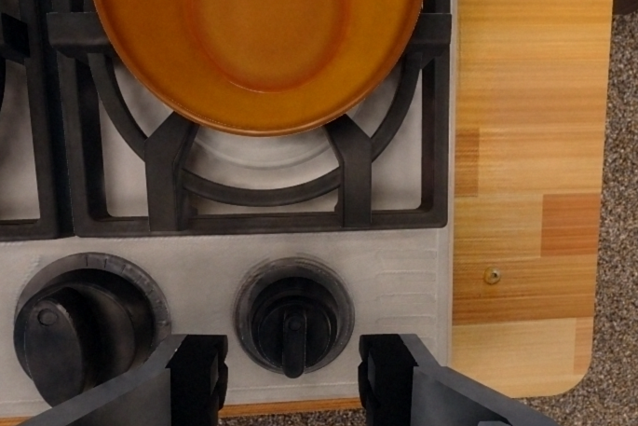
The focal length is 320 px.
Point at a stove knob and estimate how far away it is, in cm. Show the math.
Location: (281, 322)
Edge pixels: (265, 360), (322, 285)
Size in the image = √((322 - 265)² + (360 - 285)²) = 94 px
True size ≈ 3.4 cm
Distance = focal length × true size / size in the image = 320 × 3.4 / 94 = 11.6 cm
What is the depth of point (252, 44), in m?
0.101
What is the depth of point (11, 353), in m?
0.126
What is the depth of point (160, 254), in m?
0.125
